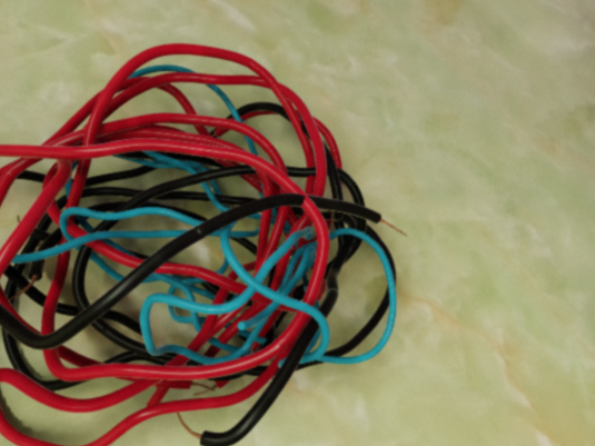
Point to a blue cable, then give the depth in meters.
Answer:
[189,301], 0.102 meters

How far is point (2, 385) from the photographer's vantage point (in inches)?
5.57

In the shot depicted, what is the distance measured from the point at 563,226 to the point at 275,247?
0.505 feet

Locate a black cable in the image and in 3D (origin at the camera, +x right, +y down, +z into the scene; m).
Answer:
[12, 321], at (-0.062, 0.022, 0.104)

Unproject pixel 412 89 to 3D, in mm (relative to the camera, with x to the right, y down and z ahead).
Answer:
(59, -68, 236)

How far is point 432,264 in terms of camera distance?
0.19 meters

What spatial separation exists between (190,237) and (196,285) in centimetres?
6.7

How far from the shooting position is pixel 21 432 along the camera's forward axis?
13.7cm

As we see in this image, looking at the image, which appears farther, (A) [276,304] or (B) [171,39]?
(B) [171,39]

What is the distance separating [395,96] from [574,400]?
156 mm

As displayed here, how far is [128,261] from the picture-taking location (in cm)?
12.9

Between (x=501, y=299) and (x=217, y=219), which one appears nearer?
(x=217, y=219)

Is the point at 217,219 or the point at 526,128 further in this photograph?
the point at 526,128

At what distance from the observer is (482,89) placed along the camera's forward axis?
0.813ft

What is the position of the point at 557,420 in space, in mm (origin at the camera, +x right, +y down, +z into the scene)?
(100, 76, 172)

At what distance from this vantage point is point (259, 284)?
0.10m

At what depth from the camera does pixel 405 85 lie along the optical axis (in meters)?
0.24

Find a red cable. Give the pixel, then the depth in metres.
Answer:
(110, 437), 0.124 metres

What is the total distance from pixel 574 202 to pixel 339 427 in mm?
163

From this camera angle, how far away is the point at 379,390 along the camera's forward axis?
0.16m
